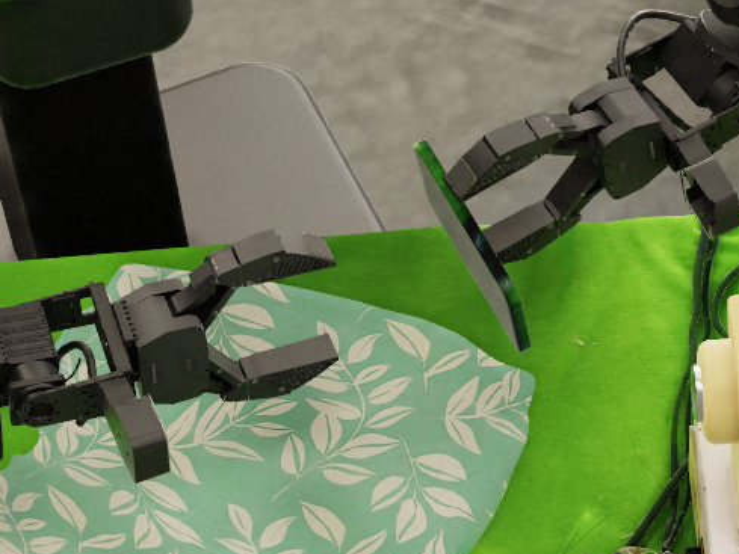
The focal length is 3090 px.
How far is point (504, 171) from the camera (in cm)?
239.4
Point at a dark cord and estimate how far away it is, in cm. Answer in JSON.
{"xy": [659, 500], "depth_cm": 245.6}
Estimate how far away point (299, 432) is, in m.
2.52
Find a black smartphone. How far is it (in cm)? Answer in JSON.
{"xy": [510, 316], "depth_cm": 236.6}
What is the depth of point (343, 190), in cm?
324.3
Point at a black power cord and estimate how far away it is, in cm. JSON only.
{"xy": [700, 257], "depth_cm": 260.9}
